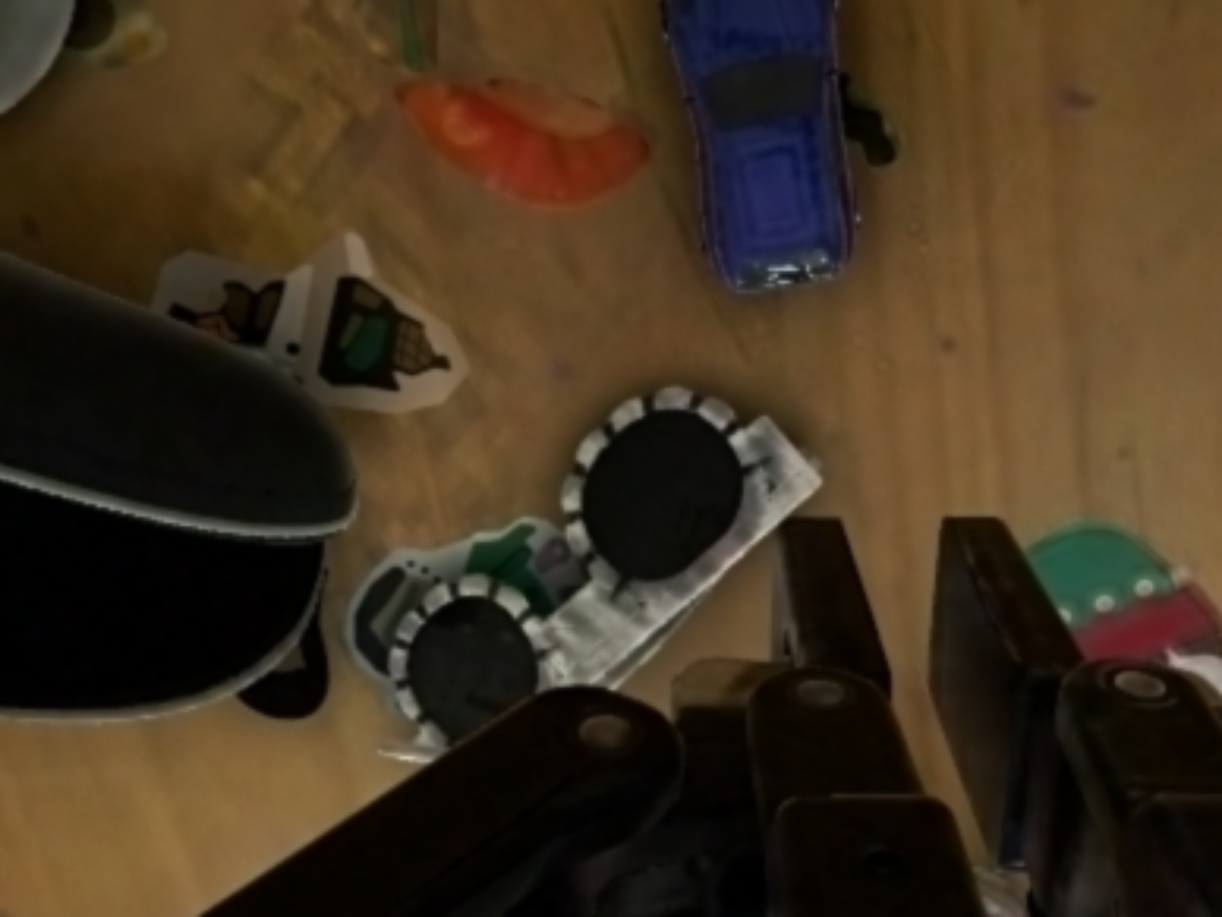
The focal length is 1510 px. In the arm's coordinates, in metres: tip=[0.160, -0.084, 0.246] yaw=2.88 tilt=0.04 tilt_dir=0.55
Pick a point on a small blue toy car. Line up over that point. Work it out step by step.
Small blue toy car: pixel (792, 209)
Where the gripper would land: (791, 267)
Gap right in the picture ≈ 0.000 m
Gap up in the picture ≈ 0.011 m
Picture right, in the arm's axes = (cos(yaw), sin(yaw)) = (cos(2.88), sin(2.88)) = (-0.966, 0.259)
Picture up, in the arm's axes = (-sin(yaw), cos(yaw)) = (-0.259, -0.966)
Move = gap right × picture right + gap up × picture up = 0.000 × (-0.966, 0.259) + 0.011 × (-0.259, -0.966) = (-0.003, -0.011) m
Target = tip + move = (0.160, -0.084) + (-0.003, -0.011) = (0.157, -0.095) m
Length of the move = √((-0.003)² + (-0.011)²) = 0.011 m
Lined up before the move (within 0.02 m)? 0.011 < 0.02, so yes
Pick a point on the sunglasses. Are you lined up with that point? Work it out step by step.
Sunglasses: pixel (622, 502)
Where the gripper would land: (791, 267)
Gap right in the picture ≈ -0.033 m
Gap up in the picture ≈ -0.055 m
Picture right, in the arm's axes = (cos(yaw), sin(yaw)) = (cos(2.88), sin(2.88)) = (-0.966, 0.259)
Picture up, in the arm's axes = (-sin(yaw), cos(yaw)) = (-0.259, -0.966)
Move = gap right × picture right + gap up × picture up = -0.033 × (-0.966, 0.259) + (-0.055) × (-0.259, -0.966) = (0.046, 0.045) m
Target = tip + move = (0.160, -0.084) + (0.046, 0.045) = (0.206, -0.039) m
Length of the move = √(0.046² + 0.045²) = 0.064 m
Lined up (within 0.02 m)? 0.064 ≥ 0.02, so no
